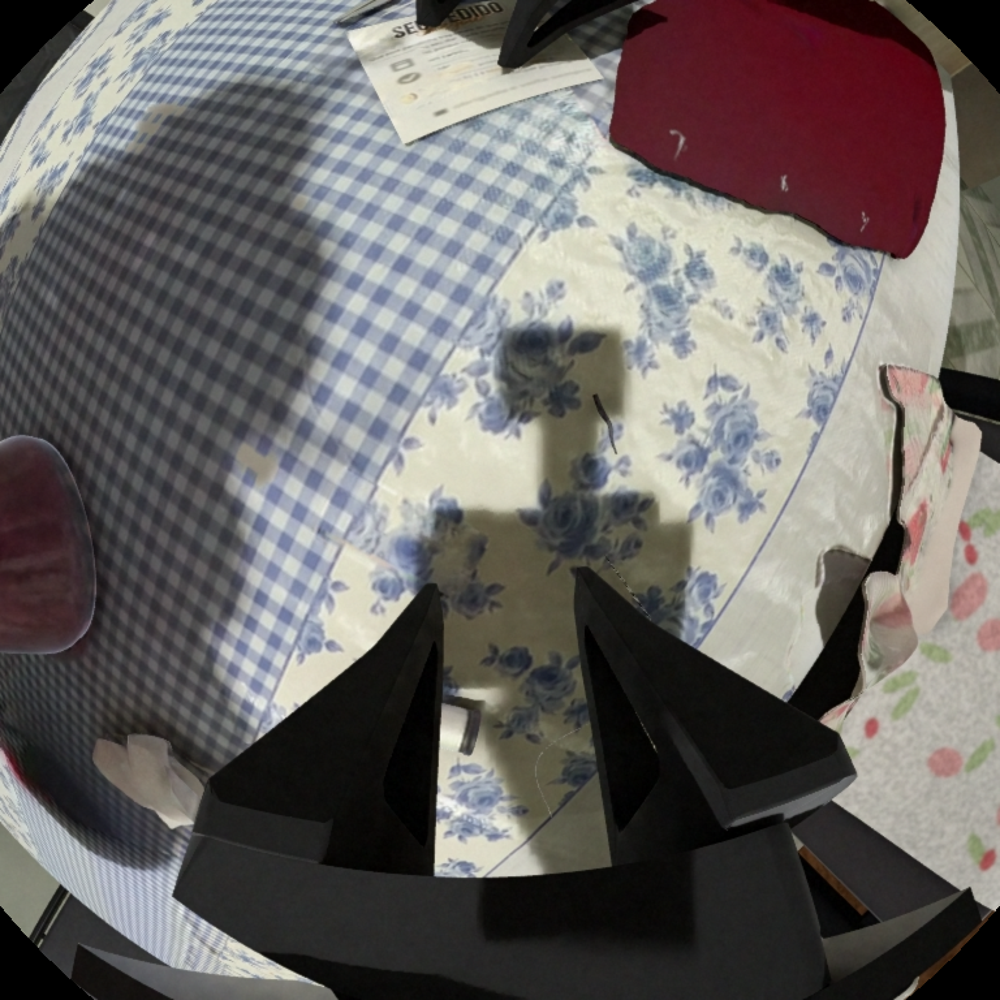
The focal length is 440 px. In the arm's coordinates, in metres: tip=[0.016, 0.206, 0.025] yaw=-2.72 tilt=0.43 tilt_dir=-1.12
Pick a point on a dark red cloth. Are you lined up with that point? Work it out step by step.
Dark red cloth: pixel (682, 93)
Where the gripper would land: (505, 543)
Gap right in the image: about 0.091 m
Gap up in the image: about 0.200 m
Image right, in the arm's axes = (cos(yaw), sin(yaw)) = (cos(-2.72), sin(-2.72)) = (-0.912, -0.409)
Image up, in the arm's axes = (-sin(yaw), cos(yaw)) = (0.409, -0.912)
Move = gap right * image right + gap up * image up = 0.091 * (-0.912, -0.409) + 0.200 * (0.409, -0.912) = (-0.001, -0.220) m
Target = tip + move = (0.016, 0.206) + (-0.001, -0.220) = (0.015, -0.014) m
Length of the move = sqrt((-0.001)^2 + (-0.220)^2) = 0.220 m
Lined up (within 0.02 m)? 0.220 >= 0.02, so no
